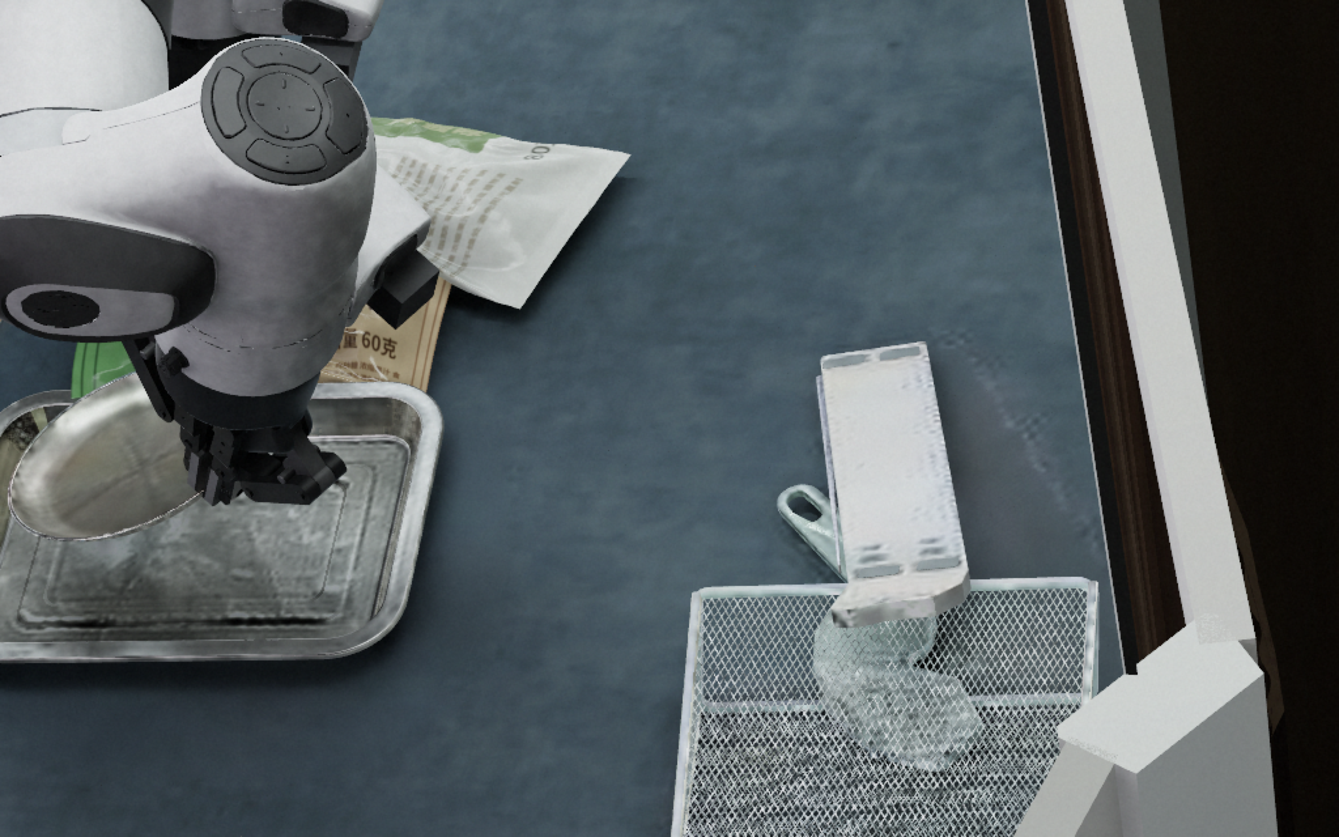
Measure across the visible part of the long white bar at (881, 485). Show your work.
Physical size ≈ 6.1 cm
Endpoints: (829, 493), (950, 475)
Size in pixels = √((950 - 829)² + (493 - 475)²) = 122 px
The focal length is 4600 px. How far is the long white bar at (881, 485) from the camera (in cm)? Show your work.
Depth = focal length × physical size / size in pixels = 4600 × 6.1 / 122 = 230.0 cm
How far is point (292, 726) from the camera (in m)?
2.208
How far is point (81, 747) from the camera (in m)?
2.222
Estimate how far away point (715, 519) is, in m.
2.252
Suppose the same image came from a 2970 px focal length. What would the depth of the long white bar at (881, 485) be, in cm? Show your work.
Depth = focal length × physical size / size in pixels = 2970 × 6.1 / 122 = 148.5 cm
